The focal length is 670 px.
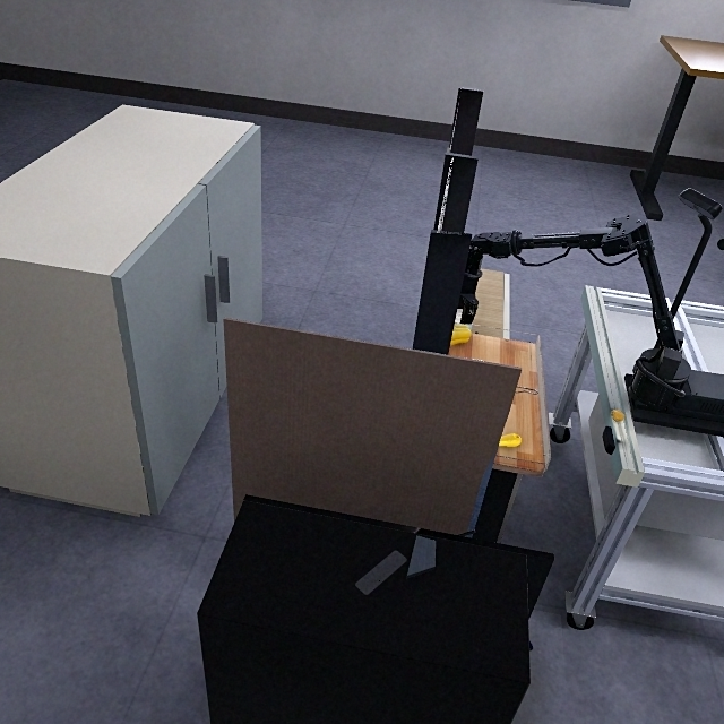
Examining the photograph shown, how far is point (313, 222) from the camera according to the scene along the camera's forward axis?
3065mm

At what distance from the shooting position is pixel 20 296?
1.294 metres

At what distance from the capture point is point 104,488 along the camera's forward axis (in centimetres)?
160.6

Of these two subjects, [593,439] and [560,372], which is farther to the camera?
[560,372]

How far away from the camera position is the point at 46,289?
4.170ft

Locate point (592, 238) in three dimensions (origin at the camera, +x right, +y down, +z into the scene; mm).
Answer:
(419, -225, 1217)

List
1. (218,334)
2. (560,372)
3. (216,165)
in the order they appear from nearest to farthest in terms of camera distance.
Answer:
(216,165) < (218,334) < (560,372)

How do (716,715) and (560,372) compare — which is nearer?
(716,715)

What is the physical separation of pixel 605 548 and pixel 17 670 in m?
1.216

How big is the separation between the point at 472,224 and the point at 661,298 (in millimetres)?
2027

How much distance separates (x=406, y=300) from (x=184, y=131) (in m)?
1.082

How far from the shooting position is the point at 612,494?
1.519 metres

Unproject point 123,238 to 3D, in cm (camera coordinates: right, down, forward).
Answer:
(-47.7, -24.8, 134.1)

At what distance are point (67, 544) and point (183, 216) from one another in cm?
83.1

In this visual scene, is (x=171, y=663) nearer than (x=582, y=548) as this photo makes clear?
Yes

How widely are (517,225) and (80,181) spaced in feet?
7.208

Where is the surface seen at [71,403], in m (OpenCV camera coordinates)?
(-0.628, 0.089, 1.448)

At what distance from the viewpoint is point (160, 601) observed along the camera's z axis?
1506mm

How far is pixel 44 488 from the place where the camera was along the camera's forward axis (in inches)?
64.84

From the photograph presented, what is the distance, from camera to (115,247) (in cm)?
131.0

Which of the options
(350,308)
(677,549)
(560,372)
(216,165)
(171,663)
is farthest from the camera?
(350,308)

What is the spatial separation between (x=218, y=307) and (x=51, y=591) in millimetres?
803

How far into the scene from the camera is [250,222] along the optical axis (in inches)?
78.66
